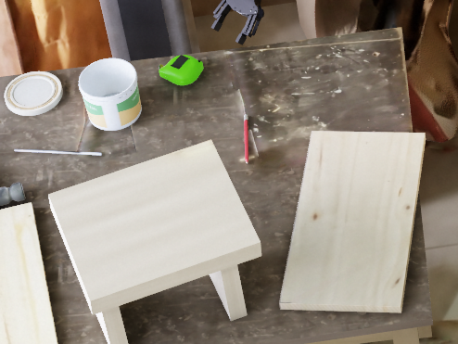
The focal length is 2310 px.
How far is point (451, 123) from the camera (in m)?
5.462
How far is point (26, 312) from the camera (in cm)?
401.9
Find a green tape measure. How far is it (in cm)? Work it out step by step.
Location: (178, 70)
Edges: (167, 62), (198, 77)
Size in pixels = √((198 - 167)² + (77 - 62)²) = 34 px
Actual size ≈ 6.6 cm
Distance from the camera = focal length · actual size / size in pixels = 2310 · 6.6 / 34 = 448.4 cm
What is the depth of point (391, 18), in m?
5.319
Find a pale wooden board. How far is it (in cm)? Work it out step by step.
Location: (362, 168)
Edges: (295, 213), (413, 229)
Size in pixels = √((413 - 295)² + (229 - 213)²) = 119 px
Actual size ≈ 21.7 cm
Distance from the camera = focal length · actual size / size in pixels = 2310 · 21.7 / 119 = 421.2 cm
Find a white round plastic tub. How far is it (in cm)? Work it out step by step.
Location: (114, 108)
Edges: (104, 58), (114, 130)
Size in pixels = √((114 - 104)² + (130 - 58)²) = 73 px
Actual size ≈ 13.9 cm
Distance from the camera = focal length · actual size / size in pixels = 2310 · 13.9 / 73 = 439.8 cm
